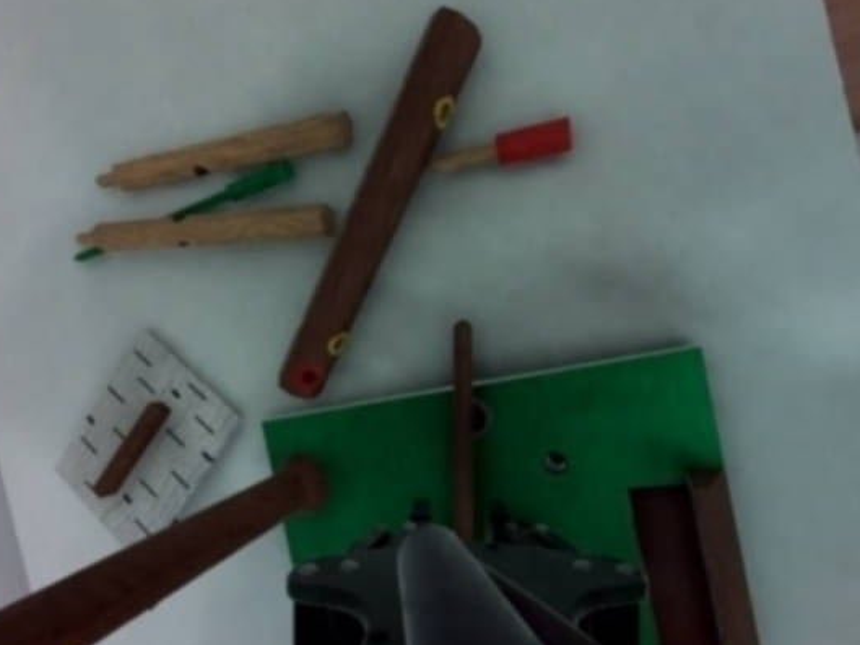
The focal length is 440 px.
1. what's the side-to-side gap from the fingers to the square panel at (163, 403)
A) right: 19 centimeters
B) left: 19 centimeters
B
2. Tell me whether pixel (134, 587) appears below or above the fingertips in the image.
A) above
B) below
B
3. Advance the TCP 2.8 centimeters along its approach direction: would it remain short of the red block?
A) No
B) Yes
A
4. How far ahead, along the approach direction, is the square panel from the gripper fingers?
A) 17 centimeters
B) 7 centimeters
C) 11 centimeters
C
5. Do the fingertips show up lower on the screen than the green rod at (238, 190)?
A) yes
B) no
A
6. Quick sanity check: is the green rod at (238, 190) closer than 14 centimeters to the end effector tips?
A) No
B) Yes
A
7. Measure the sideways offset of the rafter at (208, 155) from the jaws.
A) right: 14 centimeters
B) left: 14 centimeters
B
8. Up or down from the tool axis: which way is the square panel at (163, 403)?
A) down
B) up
B
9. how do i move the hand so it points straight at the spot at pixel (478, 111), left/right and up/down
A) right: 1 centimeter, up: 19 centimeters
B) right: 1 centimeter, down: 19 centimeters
A
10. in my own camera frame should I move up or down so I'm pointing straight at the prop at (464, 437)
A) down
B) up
B
